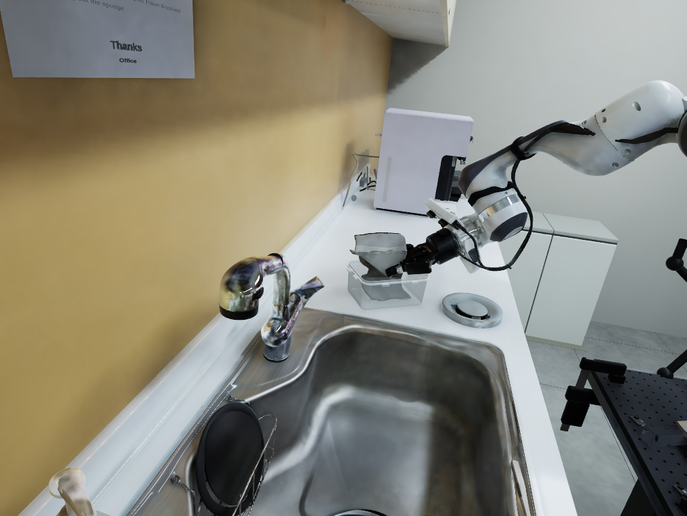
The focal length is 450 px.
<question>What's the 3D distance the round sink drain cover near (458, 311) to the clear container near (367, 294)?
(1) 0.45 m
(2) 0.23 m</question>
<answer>(2)</answer>
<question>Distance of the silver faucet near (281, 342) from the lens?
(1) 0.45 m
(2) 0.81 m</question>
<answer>(2)</answer>
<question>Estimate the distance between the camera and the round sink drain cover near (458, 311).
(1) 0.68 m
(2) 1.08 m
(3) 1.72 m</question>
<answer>(2)</answer>
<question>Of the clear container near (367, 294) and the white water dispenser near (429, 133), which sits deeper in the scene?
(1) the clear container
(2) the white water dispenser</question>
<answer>(2)</answer>
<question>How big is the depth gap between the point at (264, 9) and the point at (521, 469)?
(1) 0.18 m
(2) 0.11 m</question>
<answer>(1)</answer>
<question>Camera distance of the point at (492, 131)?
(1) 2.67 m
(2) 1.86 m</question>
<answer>(1)</answer>
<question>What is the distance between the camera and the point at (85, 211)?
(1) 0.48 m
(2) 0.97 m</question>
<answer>(1)</answer>
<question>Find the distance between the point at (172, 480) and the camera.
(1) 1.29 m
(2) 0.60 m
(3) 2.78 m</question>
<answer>(2)</answer>
